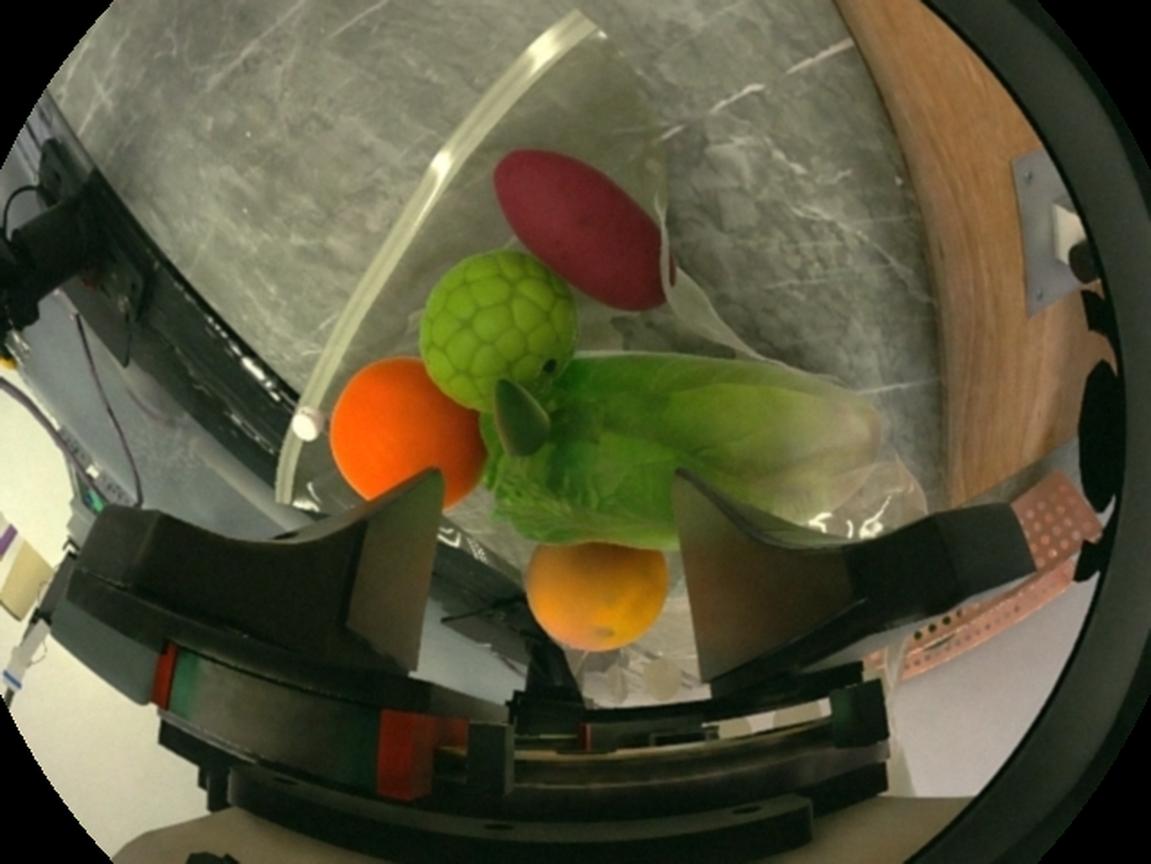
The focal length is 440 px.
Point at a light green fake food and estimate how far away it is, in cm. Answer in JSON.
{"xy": [511, 317], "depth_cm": 14.4}
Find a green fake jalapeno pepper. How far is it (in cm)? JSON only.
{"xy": [515, 420], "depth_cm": 14.6}
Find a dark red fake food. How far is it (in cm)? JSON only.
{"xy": [605, 224], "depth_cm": 13.5}
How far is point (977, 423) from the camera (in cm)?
20.8
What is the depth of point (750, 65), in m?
0.124
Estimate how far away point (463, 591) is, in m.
0.401
